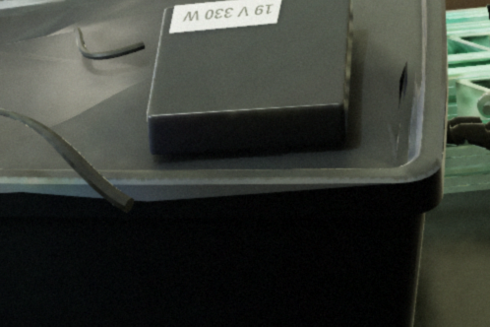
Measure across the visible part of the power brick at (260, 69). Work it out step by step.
Physical span ≈ 12.8 cm
Opposite edges: (153, 76), (351, 64)
Span in pixels = √((351 − 153)² + (76 − 64)²) = 198 px
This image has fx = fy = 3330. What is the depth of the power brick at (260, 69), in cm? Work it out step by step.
Depth = focal length × physical span / span in pixels = 3330 × 12.8 / 198 = 215.3 cm
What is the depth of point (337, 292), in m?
2.116
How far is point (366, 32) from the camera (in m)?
2.241
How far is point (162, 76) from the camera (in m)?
2.149
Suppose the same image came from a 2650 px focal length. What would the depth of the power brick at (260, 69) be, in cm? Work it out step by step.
Depth = focal length × physical span / span in pixels = 2650 × 12.8 / 198 = 171.3 cm
